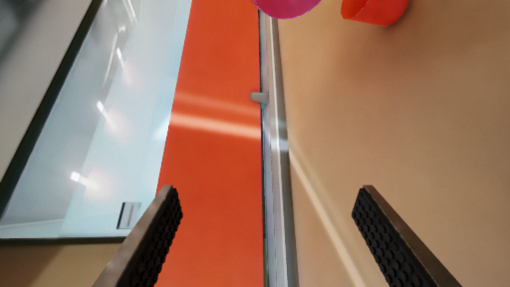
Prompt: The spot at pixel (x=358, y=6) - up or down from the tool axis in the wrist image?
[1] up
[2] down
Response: 1

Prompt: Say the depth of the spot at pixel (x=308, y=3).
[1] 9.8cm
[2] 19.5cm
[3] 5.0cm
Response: 2

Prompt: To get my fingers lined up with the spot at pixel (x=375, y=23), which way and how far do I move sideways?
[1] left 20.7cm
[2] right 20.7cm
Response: 2

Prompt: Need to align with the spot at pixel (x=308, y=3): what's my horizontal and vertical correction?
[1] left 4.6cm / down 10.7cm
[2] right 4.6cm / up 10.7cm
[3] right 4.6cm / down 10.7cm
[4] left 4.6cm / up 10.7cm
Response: 2

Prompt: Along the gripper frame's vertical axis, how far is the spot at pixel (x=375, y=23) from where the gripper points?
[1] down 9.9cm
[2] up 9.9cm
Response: 2

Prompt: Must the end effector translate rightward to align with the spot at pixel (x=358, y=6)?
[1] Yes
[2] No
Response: 1

